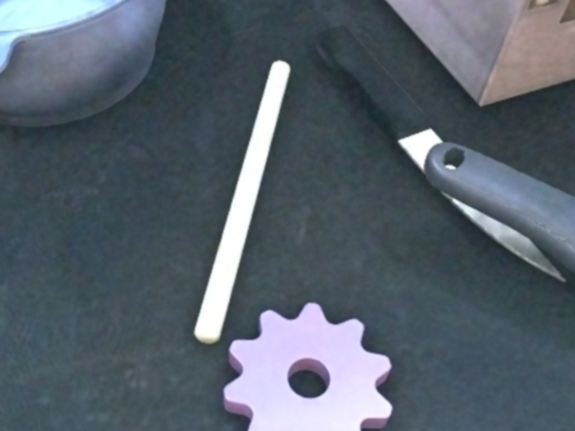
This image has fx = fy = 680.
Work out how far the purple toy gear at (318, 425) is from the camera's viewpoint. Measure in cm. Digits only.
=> 20.4
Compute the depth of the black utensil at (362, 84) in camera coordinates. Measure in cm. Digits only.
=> 29.6
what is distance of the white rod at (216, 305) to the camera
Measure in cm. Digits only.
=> 22.7
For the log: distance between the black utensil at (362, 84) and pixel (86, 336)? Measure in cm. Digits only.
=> 15.6
